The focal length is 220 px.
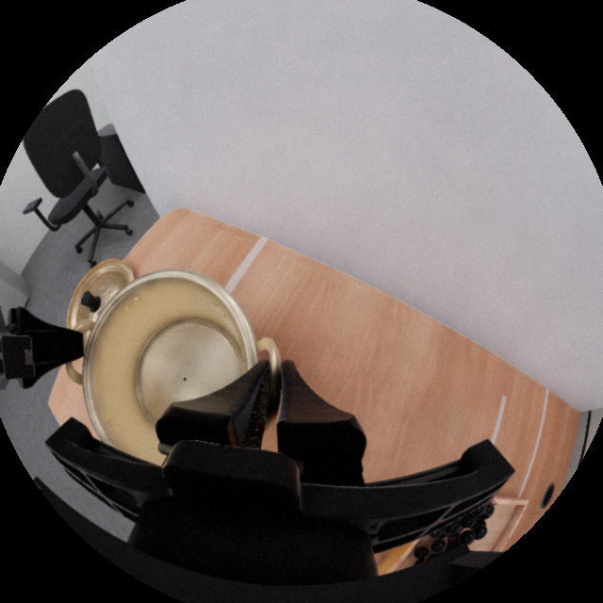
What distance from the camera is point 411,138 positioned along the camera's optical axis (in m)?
0.112

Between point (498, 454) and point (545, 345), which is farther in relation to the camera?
point (545, 345)

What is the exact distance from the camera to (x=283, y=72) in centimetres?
10.0

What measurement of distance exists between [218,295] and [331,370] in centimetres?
15.2

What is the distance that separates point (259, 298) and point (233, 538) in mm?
258

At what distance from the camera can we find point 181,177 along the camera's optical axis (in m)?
0.263

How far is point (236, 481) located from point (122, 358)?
0.224 metres

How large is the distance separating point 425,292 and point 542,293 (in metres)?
0.146

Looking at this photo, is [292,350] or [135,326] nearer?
[135,326]

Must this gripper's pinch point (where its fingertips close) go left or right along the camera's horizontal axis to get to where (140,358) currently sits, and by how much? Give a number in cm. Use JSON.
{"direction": "left", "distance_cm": 15.7}

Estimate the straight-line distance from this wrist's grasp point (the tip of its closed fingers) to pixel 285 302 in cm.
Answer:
15.6

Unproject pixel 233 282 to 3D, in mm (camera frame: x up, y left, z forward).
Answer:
(25, 88, 277)

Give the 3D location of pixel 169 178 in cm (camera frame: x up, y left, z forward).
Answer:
(19.8, 21.3, 27.6)

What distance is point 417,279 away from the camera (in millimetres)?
230

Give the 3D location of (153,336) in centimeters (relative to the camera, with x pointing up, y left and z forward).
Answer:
(-3.8, 15.8, 19.8)

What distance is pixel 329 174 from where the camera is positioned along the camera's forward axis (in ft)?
0.571

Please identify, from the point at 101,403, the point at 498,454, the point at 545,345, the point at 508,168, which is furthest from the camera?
the point at 545,345

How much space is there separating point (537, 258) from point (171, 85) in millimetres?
391

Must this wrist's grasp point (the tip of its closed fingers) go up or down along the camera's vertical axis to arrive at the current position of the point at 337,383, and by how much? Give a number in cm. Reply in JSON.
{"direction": "down", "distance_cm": 5.1}

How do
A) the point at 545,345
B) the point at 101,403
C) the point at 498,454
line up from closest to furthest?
the point at 498,454 < the point at 101,403 < the point at 545,345

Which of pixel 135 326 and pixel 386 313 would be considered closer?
pixel 135 326

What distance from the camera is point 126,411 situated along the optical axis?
0.144 m

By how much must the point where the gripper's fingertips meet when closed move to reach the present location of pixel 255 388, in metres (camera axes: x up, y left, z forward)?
(0.006, 0.004, -0.038)

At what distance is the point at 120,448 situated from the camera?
100 mm

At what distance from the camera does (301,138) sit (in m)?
0.152

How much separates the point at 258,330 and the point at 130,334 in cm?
14.4

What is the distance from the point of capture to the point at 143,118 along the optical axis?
17.1 cm
